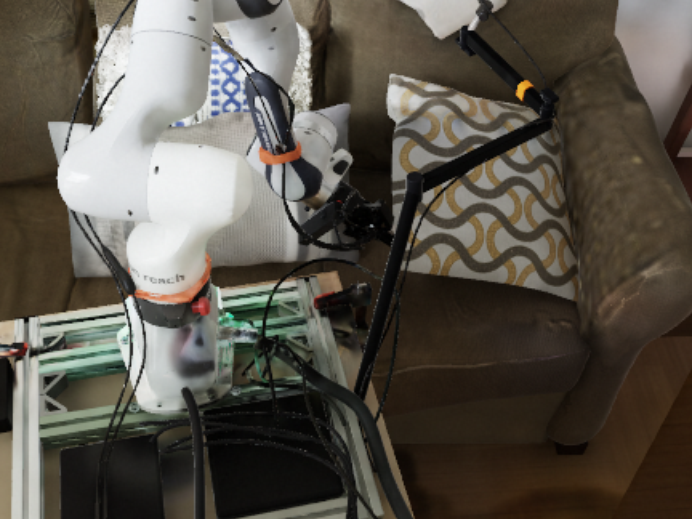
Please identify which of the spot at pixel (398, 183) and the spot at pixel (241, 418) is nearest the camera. The spot at pixel (241, 418)
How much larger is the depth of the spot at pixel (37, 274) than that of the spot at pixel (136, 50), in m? Roughly 0.7 m
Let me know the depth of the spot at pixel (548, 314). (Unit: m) Roughly 1.9 m
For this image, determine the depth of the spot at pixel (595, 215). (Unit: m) Roughly 1.9 m
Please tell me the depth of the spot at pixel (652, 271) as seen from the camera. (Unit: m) Roughly 1.7 m
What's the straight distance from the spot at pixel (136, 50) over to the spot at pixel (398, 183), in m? Roughly 0.8 m
